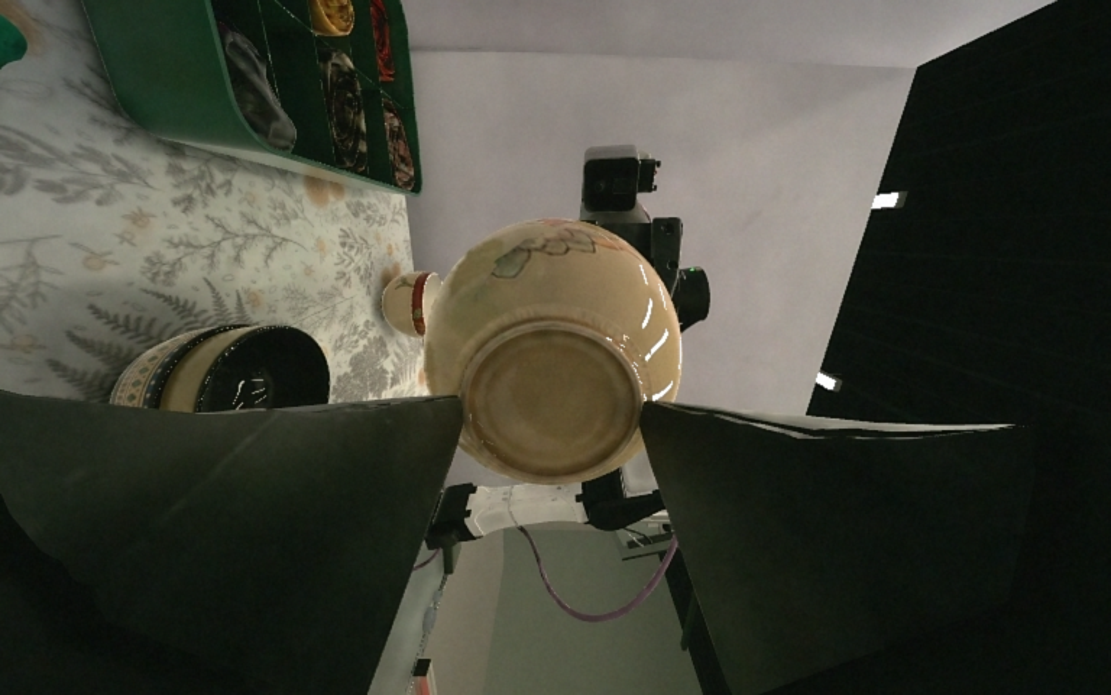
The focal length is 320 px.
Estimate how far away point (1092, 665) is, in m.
0.02
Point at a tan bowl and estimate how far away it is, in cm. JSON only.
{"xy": [530, 336], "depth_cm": 9.4}
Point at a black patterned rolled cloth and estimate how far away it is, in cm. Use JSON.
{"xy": [345, 146], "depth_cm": 34.6}
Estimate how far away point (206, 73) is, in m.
0.20
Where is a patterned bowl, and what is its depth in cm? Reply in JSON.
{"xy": [154, 378], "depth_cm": 18.9}
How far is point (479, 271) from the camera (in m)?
0.10
